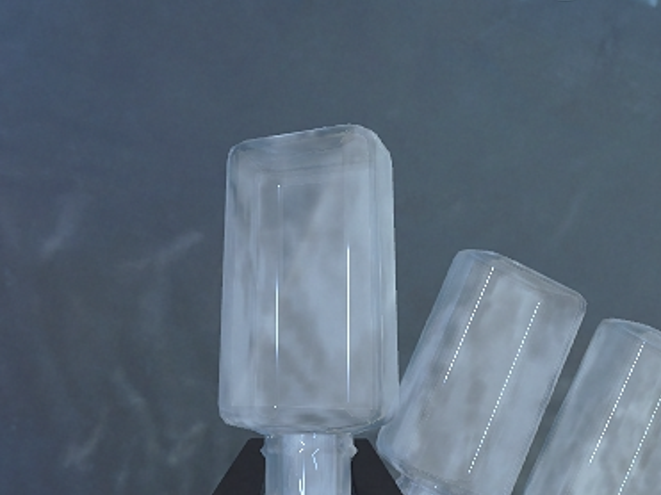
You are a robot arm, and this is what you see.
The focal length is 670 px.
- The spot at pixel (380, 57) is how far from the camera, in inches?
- 7.2 inches, roughly.
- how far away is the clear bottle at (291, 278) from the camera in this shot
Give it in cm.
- Around 13.2 centimeters.
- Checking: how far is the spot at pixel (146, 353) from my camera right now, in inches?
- Somewhere near 6.7 inches.
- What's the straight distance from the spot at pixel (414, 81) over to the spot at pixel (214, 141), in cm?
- roughly 5.8 centimeters
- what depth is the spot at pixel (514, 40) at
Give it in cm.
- It's roughly 19.4 centimeters from the lens.
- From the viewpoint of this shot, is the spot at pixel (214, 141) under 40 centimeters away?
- Yep
